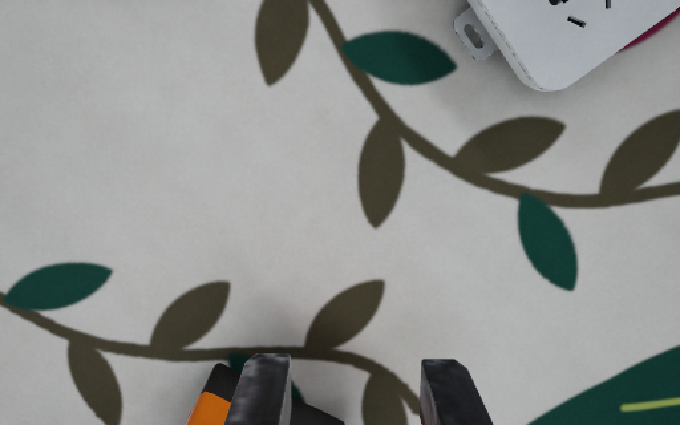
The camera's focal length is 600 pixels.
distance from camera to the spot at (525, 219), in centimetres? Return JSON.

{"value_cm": 27.3}

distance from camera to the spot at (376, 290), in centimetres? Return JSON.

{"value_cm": 27.9}

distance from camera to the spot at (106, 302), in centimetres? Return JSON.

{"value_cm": 28.0}

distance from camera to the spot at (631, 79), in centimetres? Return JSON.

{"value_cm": 25.9}

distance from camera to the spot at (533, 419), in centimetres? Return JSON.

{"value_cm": 29.5}

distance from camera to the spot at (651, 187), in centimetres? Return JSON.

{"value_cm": 27.0}

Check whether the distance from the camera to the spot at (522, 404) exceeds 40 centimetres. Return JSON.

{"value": false}

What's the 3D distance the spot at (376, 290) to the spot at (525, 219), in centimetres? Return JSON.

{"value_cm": 7.5}

